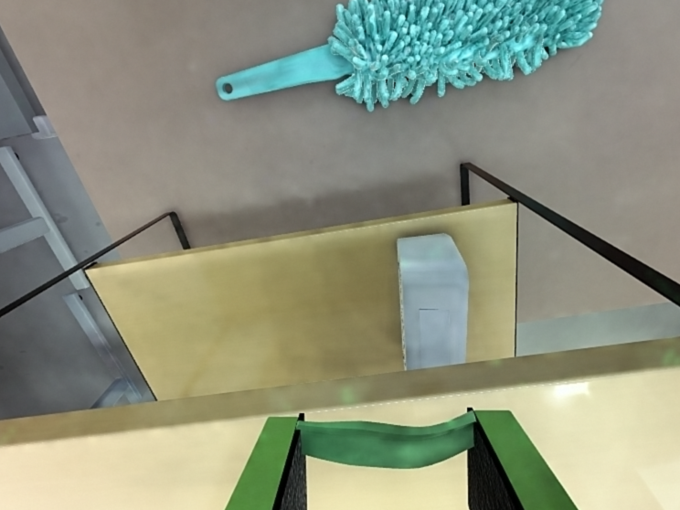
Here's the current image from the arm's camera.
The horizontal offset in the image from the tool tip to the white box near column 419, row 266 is 0.037m right.
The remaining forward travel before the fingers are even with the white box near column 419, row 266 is 0.161m.
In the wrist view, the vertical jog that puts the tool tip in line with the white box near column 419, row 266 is 0.012m up.
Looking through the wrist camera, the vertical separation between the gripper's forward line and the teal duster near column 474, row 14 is 0.237m up.
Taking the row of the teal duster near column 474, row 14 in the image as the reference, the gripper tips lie below it.
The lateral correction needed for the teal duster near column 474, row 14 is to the right.
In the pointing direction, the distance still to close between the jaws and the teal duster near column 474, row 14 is 0.261m.
